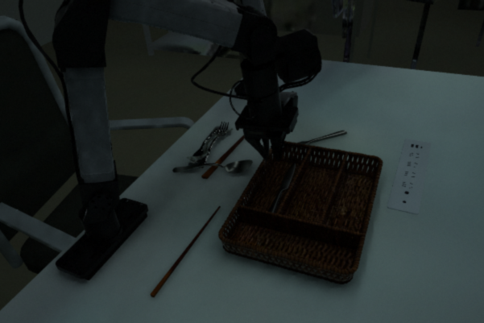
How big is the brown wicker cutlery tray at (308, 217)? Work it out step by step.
Actual size ≈ 24.7 cm
Edges: (243, 192), (368, 222)
Size in the image = √((368 − 243)² + (222 − 192)²) = 129 px
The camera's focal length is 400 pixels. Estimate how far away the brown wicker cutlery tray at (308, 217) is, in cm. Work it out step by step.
Distance from the camera = focal length × actual size / size in the image = 400 × 24.7 / 129 = 76.6 cm
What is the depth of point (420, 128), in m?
1.00
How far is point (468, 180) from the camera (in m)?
0.84
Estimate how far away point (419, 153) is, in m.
0.92
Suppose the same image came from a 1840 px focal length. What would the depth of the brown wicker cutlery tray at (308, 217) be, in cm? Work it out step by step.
Distance from the camera = focal length × actual size / size in the image = 1840 × 24.7 / 129 = 352.3 cm
